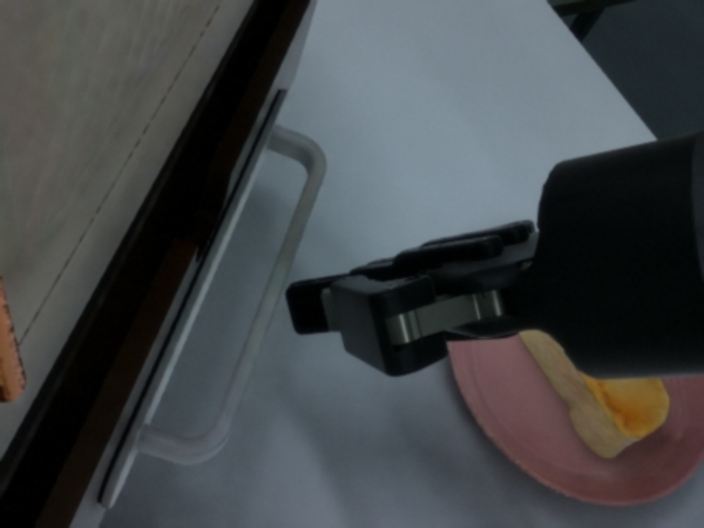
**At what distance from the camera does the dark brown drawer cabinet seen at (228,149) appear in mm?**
306 mm

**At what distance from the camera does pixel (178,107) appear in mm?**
268 mm

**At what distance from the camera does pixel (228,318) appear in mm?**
490 mm

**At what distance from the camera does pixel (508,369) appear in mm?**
521 mm

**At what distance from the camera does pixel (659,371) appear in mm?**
232 mm

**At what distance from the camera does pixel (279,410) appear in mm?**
468 mm

